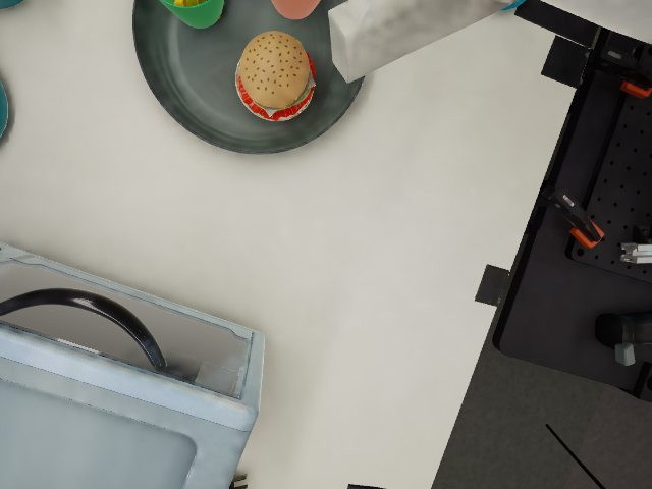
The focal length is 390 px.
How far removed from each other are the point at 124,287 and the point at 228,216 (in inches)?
5.40

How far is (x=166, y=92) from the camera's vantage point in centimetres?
41.6

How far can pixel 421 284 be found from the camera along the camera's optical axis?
49.6cm

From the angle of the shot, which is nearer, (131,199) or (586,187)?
(131,199)

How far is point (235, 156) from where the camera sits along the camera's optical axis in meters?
0.449

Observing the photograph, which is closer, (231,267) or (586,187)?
(231,267)

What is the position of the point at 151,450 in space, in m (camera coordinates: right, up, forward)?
(-0.130, -0.153, 0.282)

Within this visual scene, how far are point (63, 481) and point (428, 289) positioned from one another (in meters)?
0.407

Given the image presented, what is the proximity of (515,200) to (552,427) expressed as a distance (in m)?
1.326

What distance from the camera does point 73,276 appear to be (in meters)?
0.386

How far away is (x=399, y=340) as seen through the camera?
500mm

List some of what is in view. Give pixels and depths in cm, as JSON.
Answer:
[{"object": "toy burger", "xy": [285, 90], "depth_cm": 35.8}, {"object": "green plastic cup", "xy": [204, 11], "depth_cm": 36.4}]

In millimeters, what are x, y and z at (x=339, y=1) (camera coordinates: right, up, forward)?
(15, 273, 436)

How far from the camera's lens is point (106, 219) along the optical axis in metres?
0.438

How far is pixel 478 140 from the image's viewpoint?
0.484m

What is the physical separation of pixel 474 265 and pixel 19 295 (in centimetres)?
46.9

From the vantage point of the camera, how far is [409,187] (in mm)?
480

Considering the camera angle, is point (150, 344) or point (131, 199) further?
point (131, 199)
